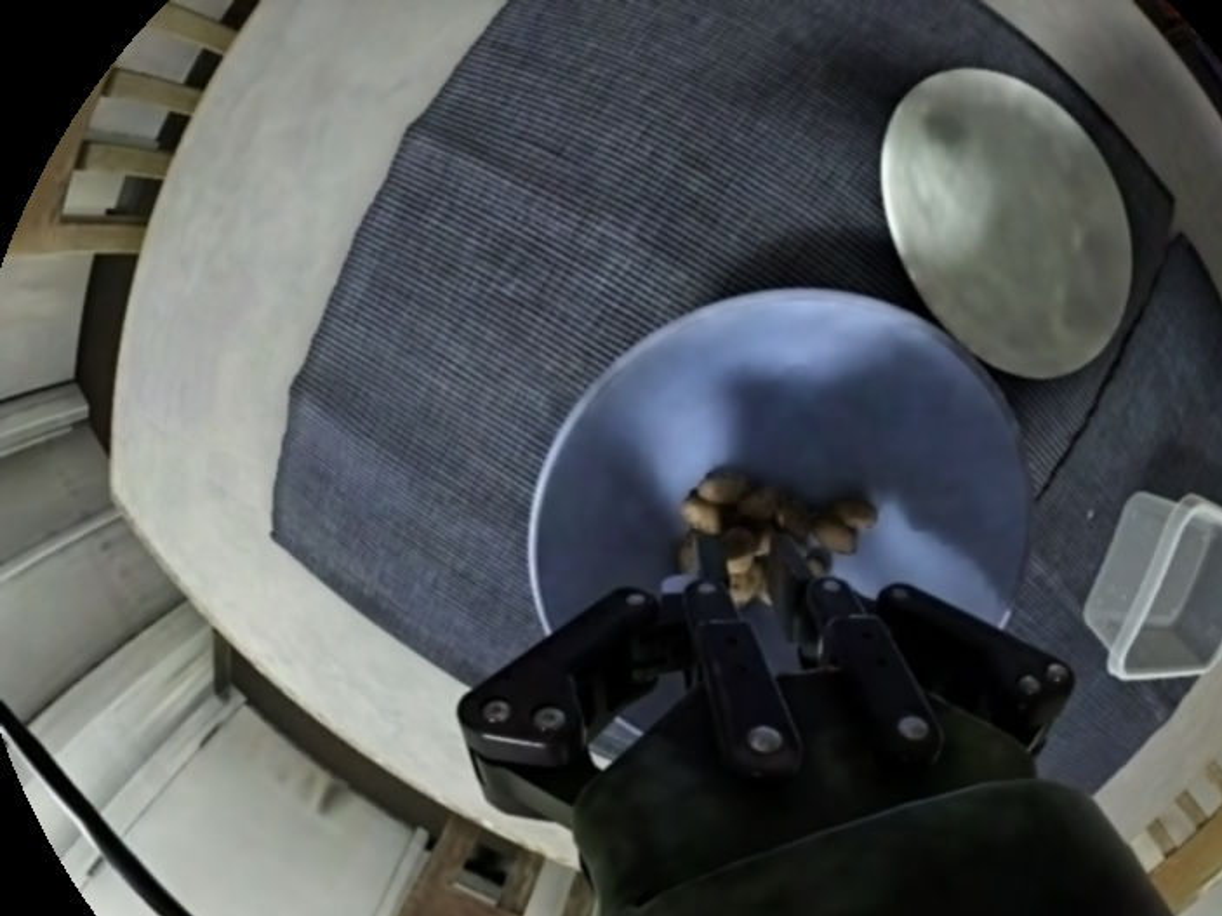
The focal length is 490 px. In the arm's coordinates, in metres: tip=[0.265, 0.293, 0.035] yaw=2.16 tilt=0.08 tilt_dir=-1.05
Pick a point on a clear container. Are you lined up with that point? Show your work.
Clear container: at (1175, 605)
Going straight down, the gripper lands at: (739, 551)
Error right in the image: about 0.329 m
Error up in the image: about -0.054 m
Image right, in the arm's axes = (cos(yaw), sin(yaw)) = (cos(2.16), sin(2.16)) = (-0.556, 0.831)
Image up, in the arm's axes = (-sin(yaw), cos(yaw)) = (-0.831, -0.556)
Move = error right * image right + error up * image up = 0.329 * (-0.556, 0.831) + (-0.054) * (-0.831, -0.556) = (-0.138, 0.303) m
Goal = tip + move = (0.265, 0.293) + (-0.138, 0.303) = (0.127, 0.596) m
Distance to move = sqrt((-0.138)^2 + 0.303^2) = 0.333 m
Lined up (within 0.02 m)? 0.333 >= 0.02, so no
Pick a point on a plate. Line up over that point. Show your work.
Plate: at (1028, 181)
Going straight down, the gripper lands at: (739, 551)
Error right in the image: about 0.126 m
Error up in the image: about 0.163 m
Image right, in the arm's axes = (cos(yaw), sin(yaw)) = (cos(2.16), sin(2.16)) = (-0.556, 0.831)
Image up, in the arm's axes = (-sin(yaw), cos(yaw)) = (-0.831, -0.556)
Move = error right * image right + error up * image up = 0.126 * (-0.556, 0.831) + 0.163 * (-0.831, -0.556) = (-0.206, 0.014) m
Goal = tip + move = (0.265, 0.293) + (-0.206, 0.014) = (0.059, 0.307) m
Distance to move = sqrt((-0.206)^2 + 0.014^2) = 0.206 m
Already lined up (within 0.02 m)? 0.206 >= 0.02, so no
